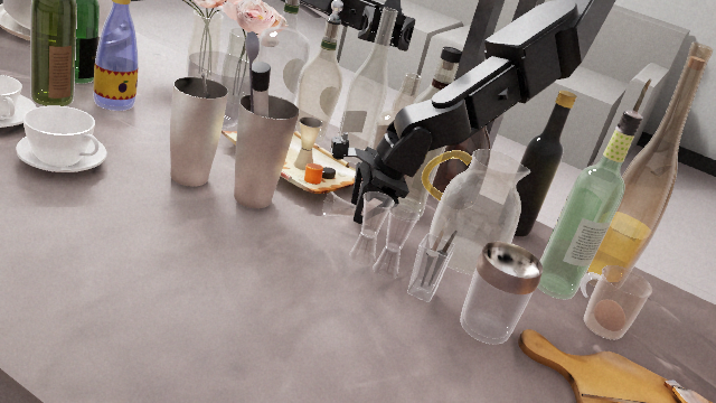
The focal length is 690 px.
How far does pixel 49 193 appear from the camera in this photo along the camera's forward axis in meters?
1.023

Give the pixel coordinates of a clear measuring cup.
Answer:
(619, 282)

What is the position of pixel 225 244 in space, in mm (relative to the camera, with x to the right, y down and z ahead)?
(-196, 64, 1015)

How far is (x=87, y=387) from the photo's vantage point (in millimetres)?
730

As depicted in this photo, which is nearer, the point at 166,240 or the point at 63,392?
the point at 63,392

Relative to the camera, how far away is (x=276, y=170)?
109.0 centimetres

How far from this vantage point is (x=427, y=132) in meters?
1.042

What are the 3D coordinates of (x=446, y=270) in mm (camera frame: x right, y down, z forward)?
(142, 110, 1096)

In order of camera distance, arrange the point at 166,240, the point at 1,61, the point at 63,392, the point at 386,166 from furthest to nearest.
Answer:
the point at 1,61 → the point at 386,166 → the point at 166,240 → the point at 63,392

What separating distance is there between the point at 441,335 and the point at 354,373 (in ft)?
0.531

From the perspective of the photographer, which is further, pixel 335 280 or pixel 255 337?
pixel 335 280

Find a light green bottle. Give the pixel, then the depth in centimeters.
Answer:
(589, 230), 103.2 centimeters

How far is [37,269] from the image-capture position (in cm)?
87.2

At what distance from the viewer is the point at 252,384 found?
0.789 meters

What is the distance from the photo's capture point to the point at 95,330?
804 millimetres

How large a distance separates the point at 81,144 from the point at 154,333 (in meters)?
0.390

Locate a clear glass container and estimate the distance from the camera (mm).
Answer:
[499,315], 925 mm

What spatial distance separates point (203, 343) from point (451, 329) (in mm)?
347

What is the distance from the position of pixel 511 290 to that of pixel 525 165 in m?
0.356

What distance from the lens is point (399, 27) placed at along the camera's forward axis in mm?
1427
